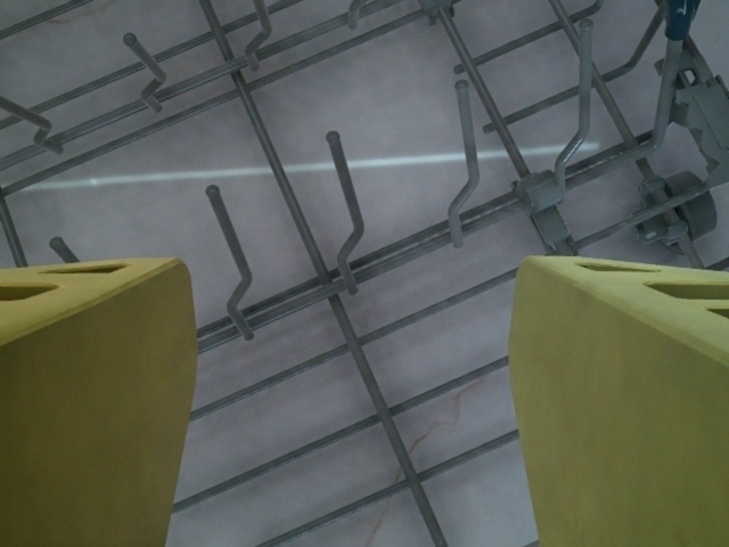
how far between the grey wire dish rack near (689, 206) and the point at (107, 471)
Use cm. They're about 30.4 cm apart.
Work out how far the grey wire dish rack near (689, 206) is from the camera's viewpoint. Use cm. Maybe 32.5 cm.
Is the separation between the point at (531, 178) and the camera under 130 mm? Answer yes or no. No.
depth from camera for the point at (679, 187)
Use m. The depth is 0.328 m.
